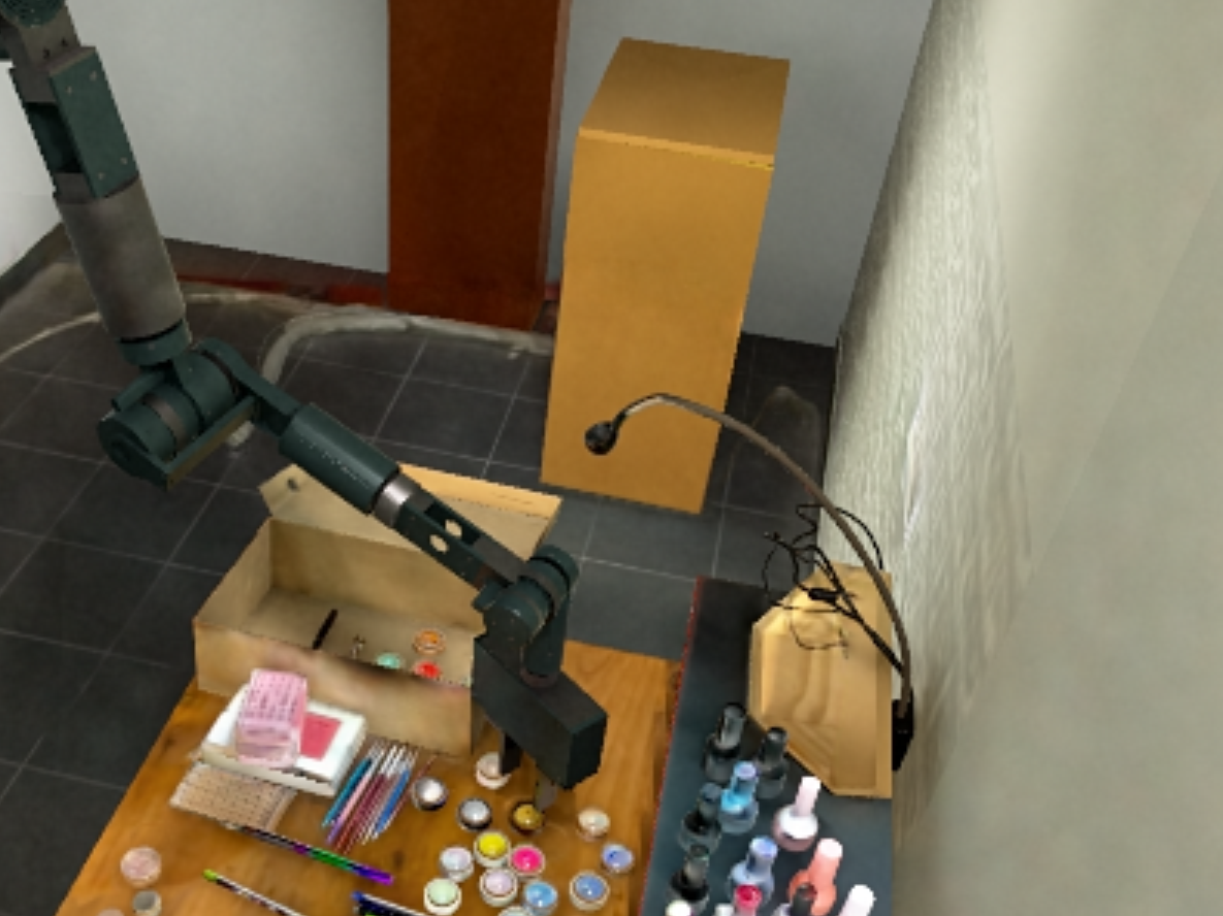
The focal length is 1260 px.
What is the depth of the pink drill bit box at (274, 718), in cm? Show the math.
True size ≈ 6.9 cm
Opposite edges: (238, 714), (303, 722)
Apparent size = √((303 - 238)² + (722 - 714)²) = 65 px
Distance = focal length · true size / apparent size = 1260 · 6.9 / 65 = 133.8 cm
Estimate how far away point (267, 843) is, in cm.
129.8
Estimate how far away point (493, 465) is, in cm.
312.0
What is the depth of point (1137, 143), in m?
0.990
